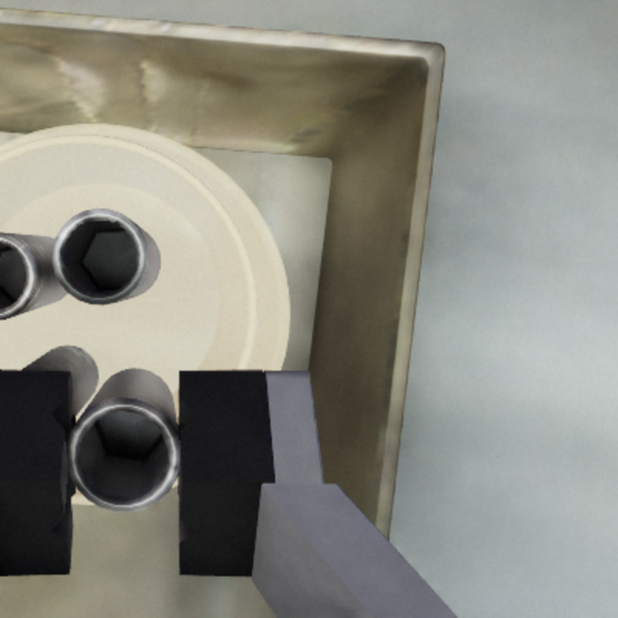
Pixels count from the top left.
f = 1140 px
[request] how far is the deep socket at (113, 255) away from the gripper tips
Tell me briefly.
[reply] 9.8 cm away.
